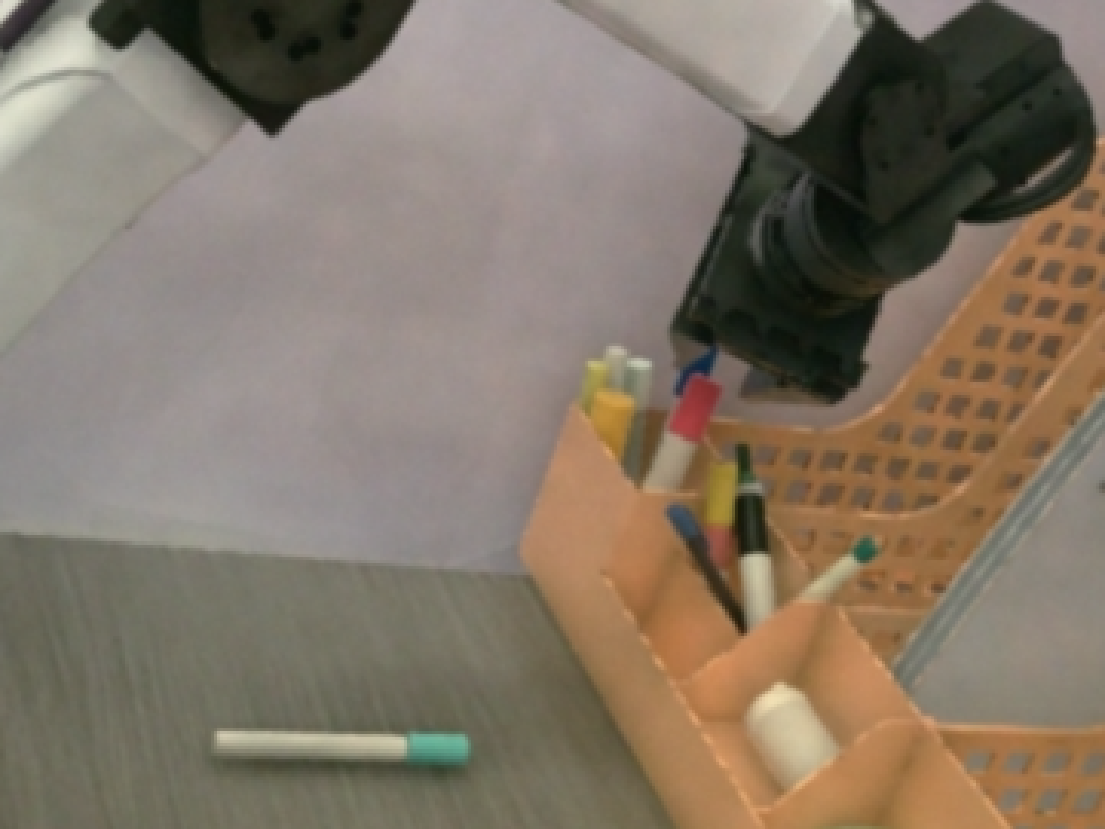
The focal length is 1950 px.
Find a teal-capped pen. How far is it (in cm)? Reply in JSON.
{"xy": [384, 744], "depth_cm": 78.5}
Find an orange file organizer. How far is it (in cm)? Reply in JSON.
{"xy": [641, 576], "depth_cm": 90.7}
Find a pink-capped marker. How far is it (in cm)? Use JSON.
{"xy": [693, 420], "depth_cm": 94.4}
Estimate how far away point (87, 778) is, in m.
0.727
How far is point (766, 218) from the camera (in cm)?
79.7
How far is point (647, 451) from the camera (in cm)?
97.7
